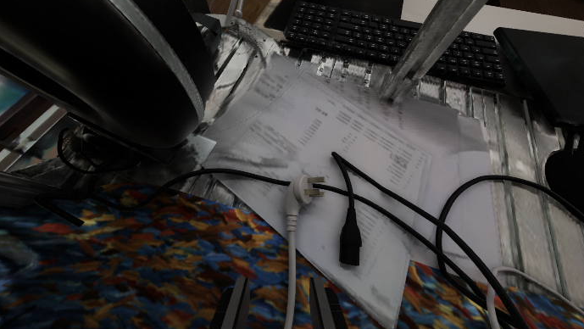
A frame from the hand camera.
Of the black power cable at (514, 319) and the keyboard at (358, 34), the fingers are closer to the black power cable.
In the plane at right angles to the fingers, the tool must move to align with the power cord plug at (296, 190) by 1.6 cm to the right and 3.1 cm up.
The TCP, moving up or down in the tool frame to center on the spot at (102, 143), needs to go 7.8 cm up.
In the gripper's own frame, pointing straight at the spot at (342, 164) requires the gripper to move up.
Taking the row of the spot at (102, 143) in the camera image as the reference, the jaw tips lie below it.
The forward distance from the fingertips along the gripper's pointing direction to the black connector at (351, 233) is 9.4 cm.
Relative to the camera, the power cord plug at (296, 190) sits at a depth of 21.7 cm.
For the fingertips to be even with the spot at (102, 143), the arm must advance 14.9 cm.
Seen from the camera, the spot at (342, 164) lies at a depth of 24.7 cm.
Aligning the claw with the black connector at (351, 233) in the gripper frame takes 7.5 cm to the right and 1.3 cm down.
